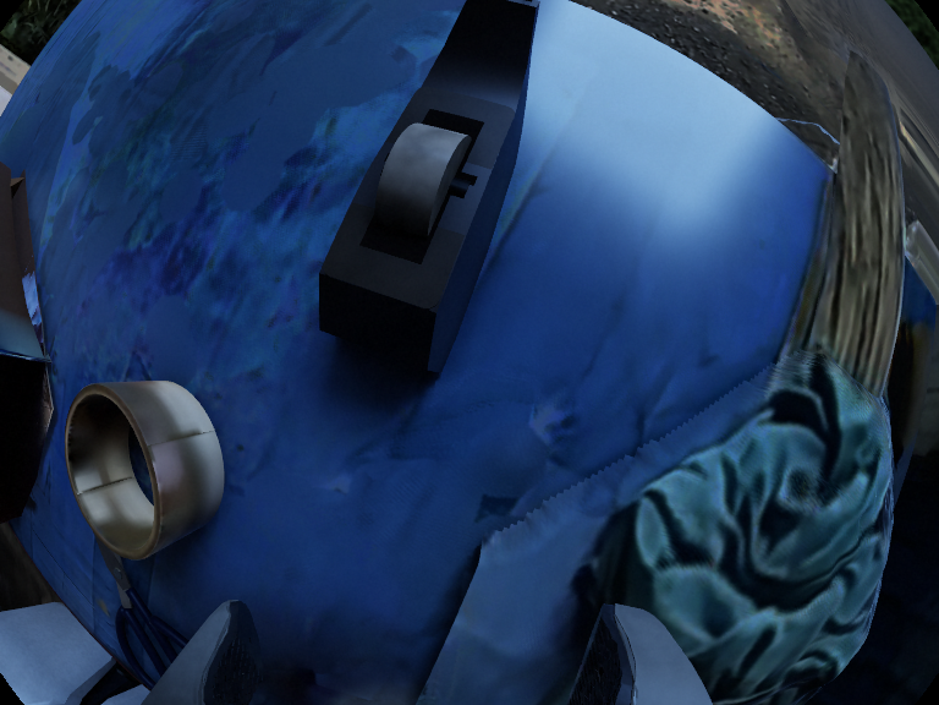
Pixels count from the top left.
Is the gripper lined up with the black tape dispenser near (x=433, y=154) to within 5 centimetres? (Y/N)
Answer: N
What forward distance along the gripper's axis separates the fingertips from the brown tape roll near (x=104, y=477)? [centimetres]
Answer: 5.2 centimetres
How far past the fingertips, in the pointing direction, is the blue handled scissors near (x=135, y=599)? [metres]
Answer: 0.042 metres
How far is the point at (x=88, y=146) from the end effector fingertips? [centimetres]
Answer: 39.8 centimetres
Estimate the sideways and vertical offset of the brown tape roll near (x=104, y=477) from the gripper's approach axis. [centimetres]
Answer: 18.6 centimetres left, 1.0 centimetres down
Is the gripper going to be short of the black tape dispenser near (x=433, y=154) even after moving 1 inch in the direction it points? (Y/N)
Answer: Y
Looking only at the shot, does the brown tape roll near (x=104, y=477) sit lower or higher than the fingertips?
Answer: higher
